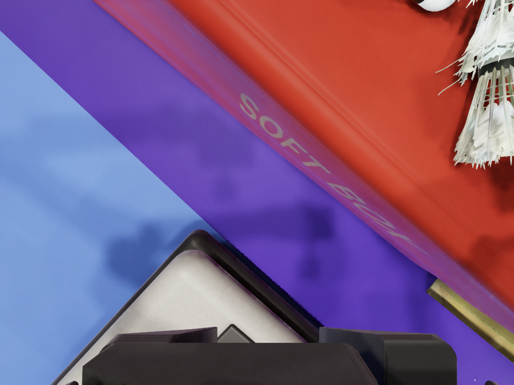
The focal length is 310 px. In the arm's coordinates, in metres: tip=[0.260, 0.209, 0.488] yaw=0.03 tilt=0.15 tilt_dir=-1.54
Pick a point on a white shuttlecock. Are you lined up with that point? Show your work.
White shuttlecock: pixel (501, 33)
Spot straight below the gripper: (259, 193)
Gap right in the image: about 0.138 m
Gap up in the image: about 0.164 m
Image right, in the arm's axes = (cos(yaw), sin(yaw)) = (cos(0.03), sin(0.03)) = (1.000, 0.030)
Image up, in the arm's axes = (-sin(yaw), cos(yaw)) = (-0.030, 1.000)
Move = gap right * image right + gap up * image up = 0.138 * (1.000, 0.030) + 0.164 * (-0.030, 1.000) = (0.133, 0.168) m
Goal = tip + move = (0.260, 0.209) + (0.133, 0.168) = (0.393, 0.377) m
Distance to move = sqrt(0.133^2 + 0.168^2) = 0.214 m
Lined up (within 0.02 m)? 0.214 >= 0.02, so no
